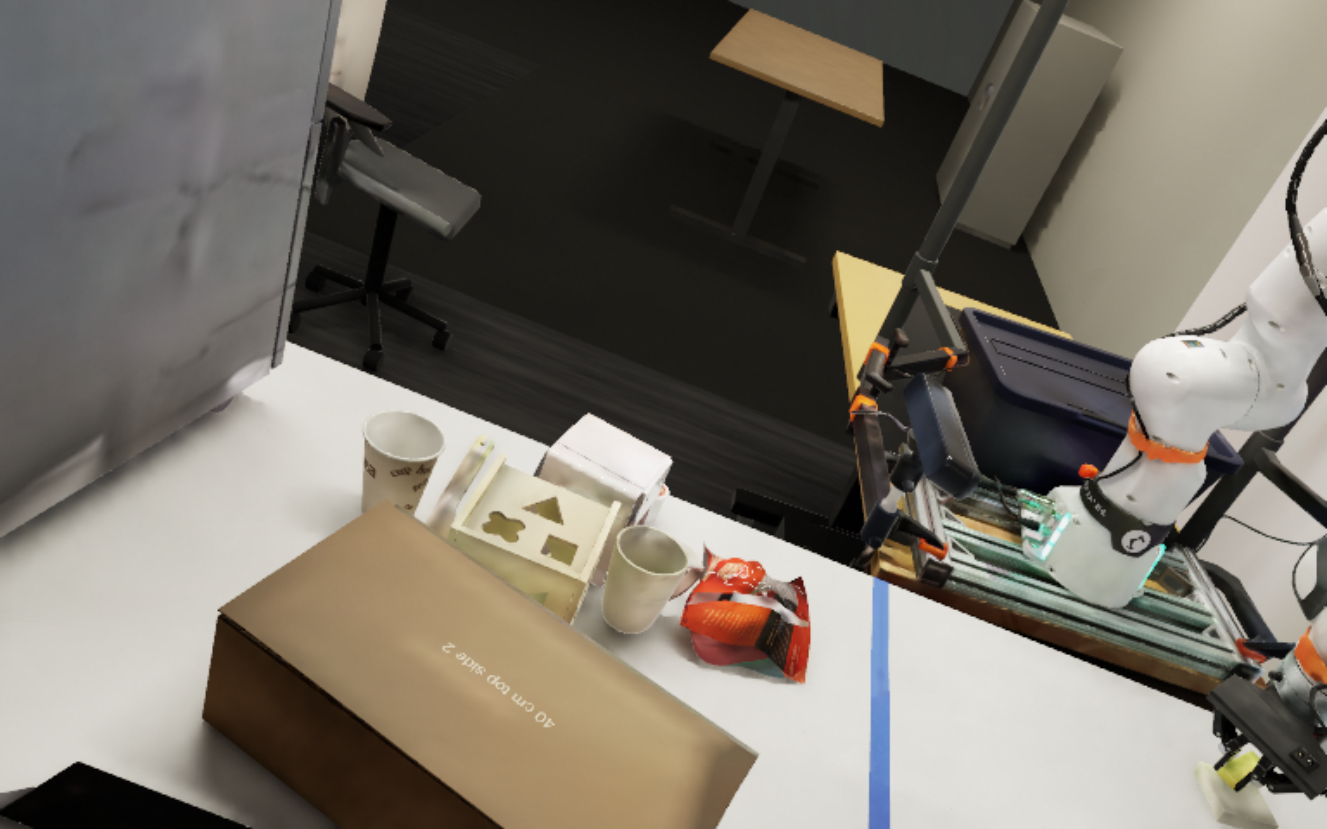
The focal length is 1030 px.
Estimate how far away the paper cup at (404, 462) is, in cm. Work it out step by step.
True size ~ 7.7 cm
Endpoints: (363, 461), (435, 463)
Apparent size = sqrt((435 - 363)**2 + (463 - 461)**2) = 72 px
Distance = focal length * true size / apparent size = 1030 * 7.7 / 72 = 110.2 cm
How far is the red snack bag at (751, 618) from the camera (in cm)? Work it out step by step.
True size ~ 10.9 cm
Endpoints: (737, 666), (766, 573)
Apparent size = sqrt((766 - 737)**2 + (666 - 573)**2) = 97 px
Distance = focal length * true size / apparent size = 1030 * 10.9 / 97 = 115.7 cm
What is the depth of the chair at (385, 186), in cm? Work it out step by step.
True size ~ 41.4 cm
Endpoints: (318, 176), (480, 202)
Apparent size = sqrt((480 - 318)**2 + (202 - 176)**2) = 164 px
Distance = focal length * true size / apparent size = 1030 * 41.4 / 164 = 260.0 cm
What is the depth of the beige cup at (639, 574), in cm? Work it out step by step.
True size ~ 11.6 cm
Endpoints: (601, 611), (677, 538)
Apparent size = sqrt((677 - 601)**2 + (611 - 538)**2) = 105 px
Distance = focal length * true size / apparent size = 1030 * 11.6 / 105 = 113.8 cm
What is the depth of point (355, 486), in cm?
119.4
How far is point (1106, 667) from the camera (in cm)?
147.3
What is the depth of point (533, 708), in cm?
83.2
